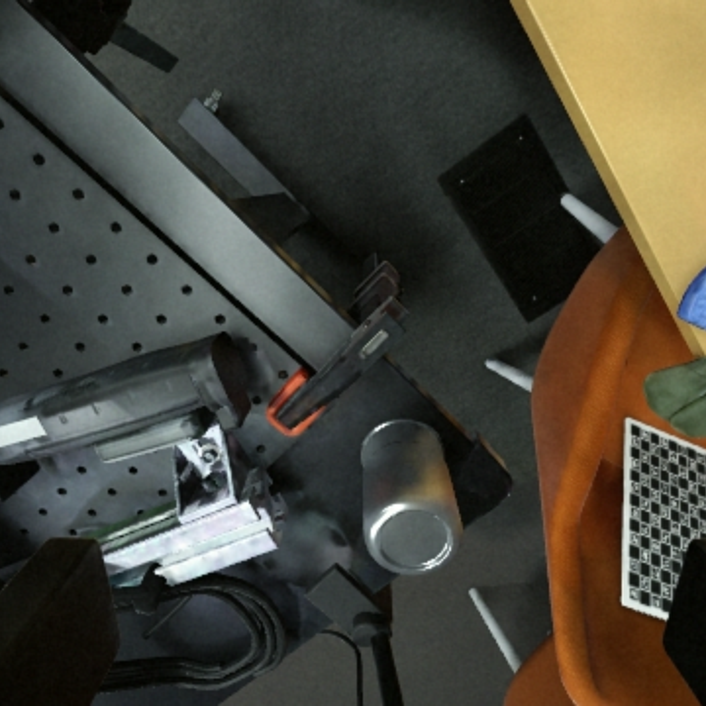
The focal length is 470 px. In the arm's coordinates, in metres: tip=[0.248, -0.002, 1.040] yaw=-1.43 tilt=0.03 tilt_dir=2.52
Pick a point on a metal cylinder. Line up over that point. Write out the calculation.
Metal cylinder: at (426, 540)
Going straight down, the gripper lands at: (364, 207)
Error right in the picture ≈ 0.030 m
Error up in the picture ≈ -0.120 m
Picture right, in the arm's axes = (cos(yaw), sin(yaw)) = (cos(-1.43), sin(-1.43)) = (0.140, -0.990)
Picture up, in the arm's axes = (-sin(yaw), cos(yaw)) = (0.990, 0.140)
Move = error right × picture right + error up × picture up = 0.030 × (0.140, -0.990) + (-0.120) × (0.990, 0.140) = (-0.115, -0.046) m
New position = tip + move = (0.248, -0.002) + (-0.115, -0.046) = (0.133, -0.048) m
Length of the move = √((-0.115)² + (-0.046)²) = 0.124 m
Already lined up (within 0.02 m)? 0.124 ≥ 0.02, so no
